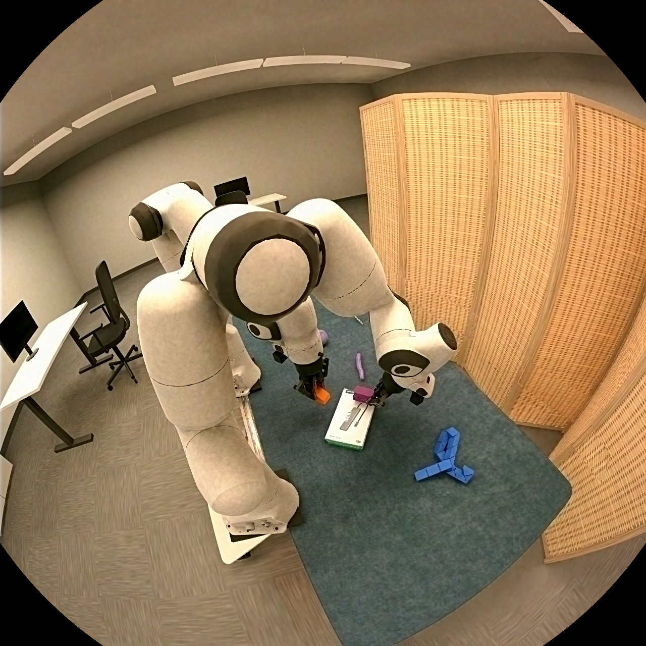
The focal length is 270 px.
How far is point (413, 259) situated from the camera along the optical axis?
1512 millimetres

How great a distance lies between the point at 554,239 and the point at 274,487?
1.233 metres

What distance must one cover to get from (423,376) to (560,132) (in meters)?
0.992

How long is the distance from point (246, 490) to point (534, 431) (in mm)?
1755

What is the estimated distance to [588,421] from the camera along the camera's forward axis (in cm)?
68.5

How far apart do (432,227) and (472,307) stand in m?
0.546

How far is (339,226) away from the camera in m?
0.295

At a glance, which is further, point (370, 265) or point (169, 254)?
point (169, 254)

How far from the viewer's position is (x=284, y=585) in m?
0.840

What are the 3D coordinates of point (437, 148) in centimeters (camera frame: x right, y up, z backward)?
(56.1, 85.4, -103.9)

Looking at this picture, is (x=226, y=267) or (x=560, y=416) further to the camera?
(x=560, y=416)

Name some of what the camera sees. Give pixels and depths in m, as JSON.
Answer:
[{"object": "white box", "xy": [343, 423], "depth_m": 0.759}, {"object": "blue snake puzzle", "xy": [447, 461], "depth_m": 0.577}]

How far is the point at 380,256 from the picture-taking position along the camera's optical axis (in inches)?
73.68

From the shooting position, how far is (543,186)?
0.701 meters

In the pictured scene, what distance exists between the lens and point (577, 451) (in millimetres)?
666

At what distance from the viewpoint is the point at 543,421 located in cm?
117.4

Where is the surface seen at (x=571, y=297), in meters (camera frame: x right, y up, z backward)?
(1.037, 0.106, -0.781)

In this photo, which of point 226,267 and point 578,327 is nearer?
point 226,267
